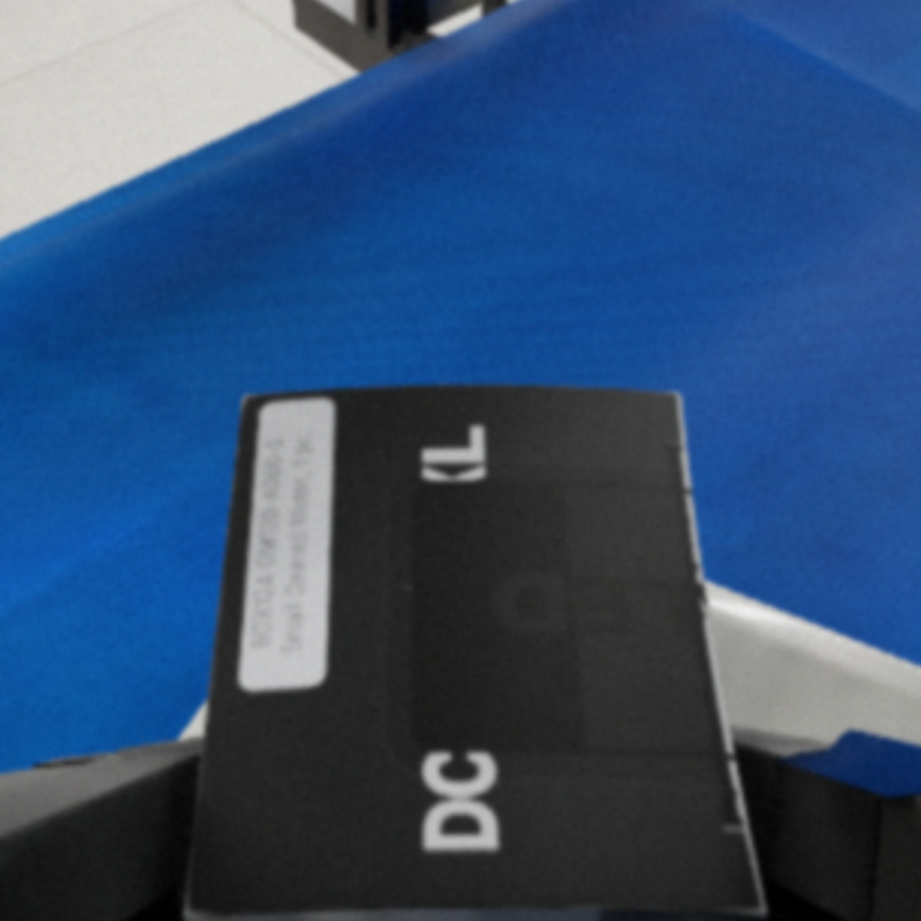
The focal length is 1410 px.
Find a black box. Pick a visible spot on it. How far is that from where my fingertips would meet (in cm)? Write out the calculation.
Where the fingertips would meet: at (462, 782), depth: about 15.6 cm
Black box: at (498, 832), depth: about 11.6 cm
Ahead = object depth - fingertip depth = 11.6 - 15.6 = -4.0 cm
Right of the fingertips: about 0.2 cm
Down from the fingertips: about -0.5 cm
Straight-line distance = sqrt(ahead^2 + right^2 + down^2) = sqrt((-4.0)^2 + 0.2^2 + (-0.5)^2) = 4.0 cm
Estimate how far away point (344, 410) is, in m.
0.15
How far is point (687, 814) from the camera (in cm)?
11.8
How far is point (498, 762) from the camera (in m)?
0.12
